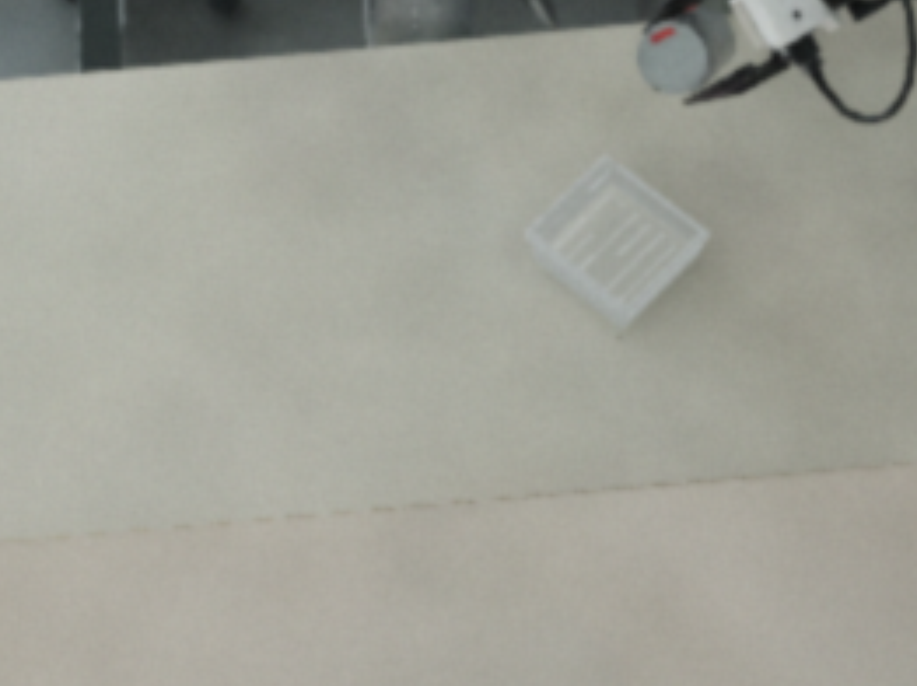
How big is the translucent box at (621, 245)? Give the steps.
Physical span ~ 10.1 cm
Edges: (560, 196), (667, 283)
Apparent span = sqrt((667 - 560)**2 + (283 - 196)**2) = 138 px
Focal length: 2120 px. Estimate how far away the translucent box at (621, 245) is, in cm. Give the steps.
Distance = focal length * physical span / apparent span = 2120 * 10.1 / 138 = 155.2 cm
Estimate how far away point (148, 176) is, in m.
1.640
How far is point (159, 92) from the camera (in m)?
1.680
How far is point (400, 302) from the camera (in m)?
1.572
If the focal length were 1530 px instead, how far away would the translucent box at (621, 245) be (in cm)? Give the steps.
Distance = focal length * physical span / apparent span = 1530 * 10.1 / 138 = 112.0 cm
